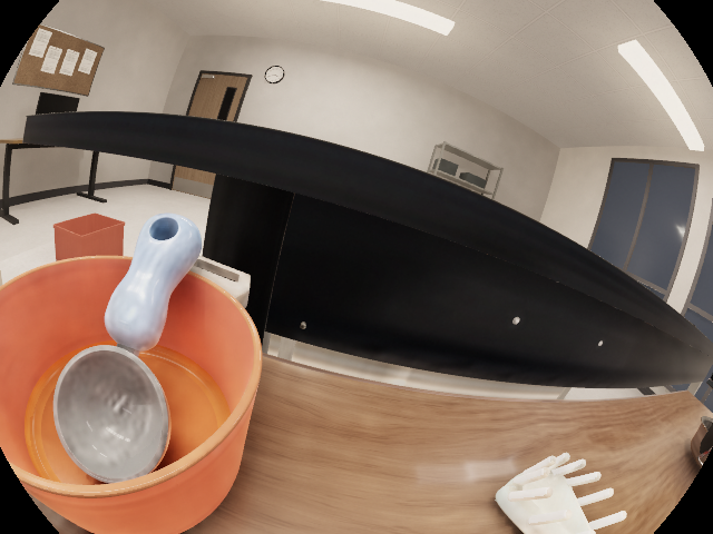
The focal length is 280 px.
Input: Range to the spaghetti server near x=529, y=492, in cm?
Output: 5.3
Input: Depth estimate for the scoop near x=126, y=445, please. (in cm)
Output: 4.6
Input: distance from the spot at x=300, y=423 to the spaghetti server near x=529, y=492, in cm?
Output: 8.3
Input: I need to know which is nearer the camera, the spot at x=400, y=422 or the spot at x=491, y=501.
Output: spot at x=491, y=501
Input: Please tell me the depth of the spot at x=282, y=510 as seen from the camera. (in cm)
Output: 5.3
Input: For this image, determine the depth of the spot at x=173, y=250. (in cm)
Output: 6.8
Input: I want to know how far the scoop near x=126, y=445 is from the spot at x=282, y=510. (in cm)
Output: 4.7
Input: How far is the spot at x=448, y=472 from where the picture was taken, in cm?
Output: 7.8
